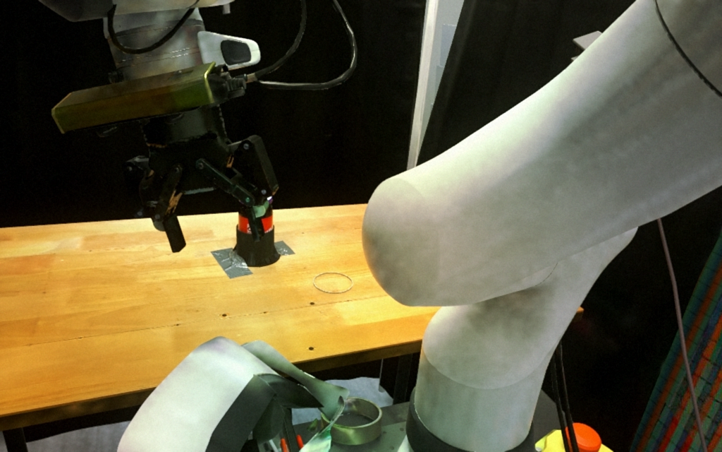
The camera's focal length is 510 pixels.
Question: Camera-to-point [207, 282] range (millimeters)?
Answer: 990 mm.

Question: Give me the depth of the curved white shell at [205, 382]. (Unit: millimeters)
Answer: 453 mm.

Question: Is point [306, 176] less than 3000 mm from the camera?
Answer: Yep.

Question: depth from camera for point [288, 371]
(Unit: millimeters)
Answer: 549 mm.

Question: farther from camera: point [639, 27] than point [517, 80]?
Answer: Nope.

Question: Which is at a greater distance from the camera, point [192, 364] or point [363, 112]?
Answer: Point [363, 112].

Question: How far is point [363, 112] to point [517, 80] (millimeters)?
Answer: 506 mm.

